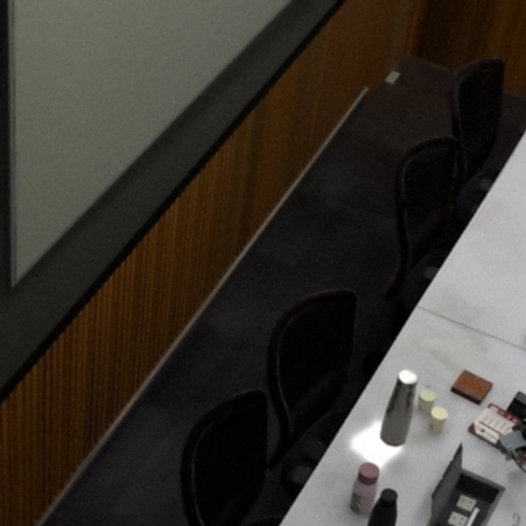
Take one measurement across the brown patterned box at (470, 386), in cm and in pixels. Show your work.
Real span ≈ 10.7 cm
Endpoints: (457, 379), (487, 395)
Span in pixels = √((487 - 457)² + (395 - 379)²) = 34 px
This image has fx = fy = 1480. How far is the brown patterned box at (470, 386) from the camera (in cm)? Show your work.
Depth = focal length × real span / span in pixels = 1480 × 10.7 / 34 = 465.8 cm
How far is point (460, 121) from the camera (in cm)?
542.5
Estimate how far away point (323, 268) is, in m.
6.116
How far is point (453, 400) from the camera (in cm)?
463.1
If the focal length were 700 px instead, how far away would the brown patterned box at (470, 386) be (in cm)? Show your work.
Depth = focal length × real span / span in pixels = 700 × 10.7 / 34 = 220.3 cm
